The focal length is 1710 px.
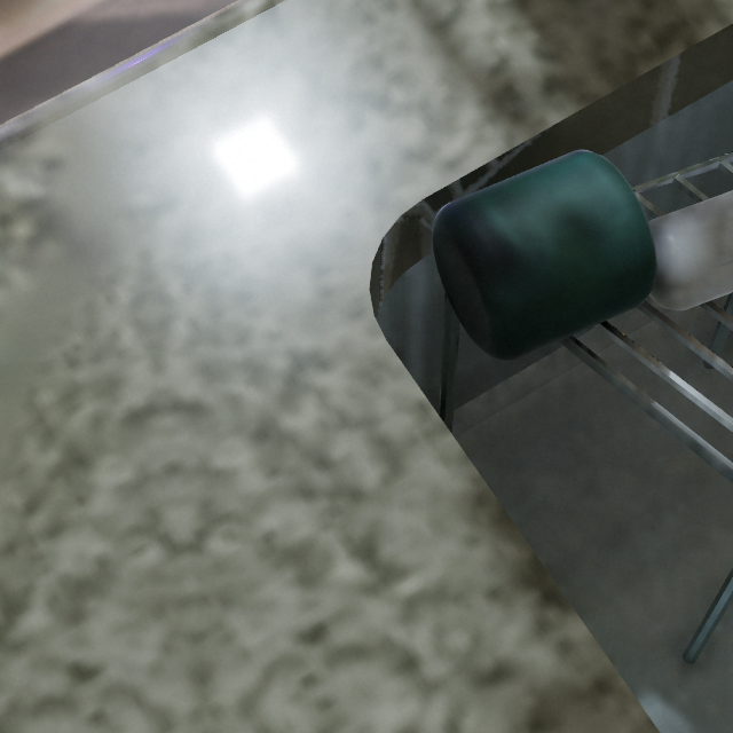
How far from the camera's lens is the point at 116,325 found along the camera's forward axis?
51.4 centimetres

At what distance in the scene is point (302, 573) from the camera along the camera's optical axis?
0.479 metres

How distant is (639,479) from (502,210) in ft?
0.810

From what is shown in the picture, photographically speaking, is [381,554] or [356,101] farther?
[356,101]

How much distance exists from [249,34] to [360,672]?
0.214 m

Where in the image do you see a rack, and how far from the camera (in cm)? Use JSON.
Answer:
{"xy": [716, 462], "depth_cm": 52.2}

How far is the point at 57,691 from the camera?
46.8 cm

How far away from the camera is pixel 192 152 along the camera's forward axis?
0.538 m

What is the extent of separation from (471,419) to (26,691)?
0.300m

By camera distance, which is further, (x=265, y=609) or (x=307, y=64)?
(x=307, y=64)

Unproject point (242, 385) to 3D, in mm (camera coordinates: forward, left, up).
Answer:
(504, 37, -6)

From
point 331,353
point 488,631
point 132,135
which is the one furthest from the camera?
point 132,135

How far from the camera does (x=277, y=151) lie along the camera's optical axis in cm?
53.7

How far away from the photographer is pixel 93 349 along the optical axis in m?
0.511

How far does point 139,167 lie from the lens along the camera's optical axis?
537mm

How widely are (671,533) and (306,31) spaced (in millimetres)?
274

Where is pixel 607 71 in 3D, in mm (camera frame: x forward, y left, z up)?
(546, -77, 94)

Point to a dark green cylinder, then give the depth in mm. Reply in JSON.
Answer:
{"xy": [581, 255], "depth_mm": 498}

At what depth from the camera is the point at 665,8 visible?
0.555m
